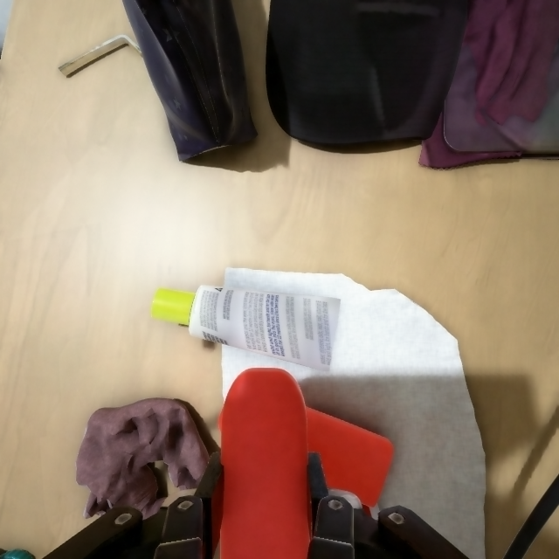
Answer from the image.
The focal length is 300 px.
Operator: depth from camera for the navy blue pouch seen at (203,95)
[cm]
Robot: Around 16.8 centimeters.
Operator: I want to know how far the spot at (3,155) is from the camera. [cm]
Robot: Around 23.2 centimeters.
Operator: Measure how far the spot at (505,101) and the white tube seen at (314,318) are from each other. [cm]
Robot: Around 21.3 centimeters.
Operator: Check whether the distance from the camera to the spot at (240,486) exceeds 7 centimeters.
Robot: Yes.
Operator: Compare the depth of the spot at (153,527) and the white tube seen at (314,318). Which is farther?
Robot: The white tube seen at (314,318).
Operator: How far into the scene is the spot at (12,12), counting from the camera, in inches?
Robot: Around 9.6 inches.
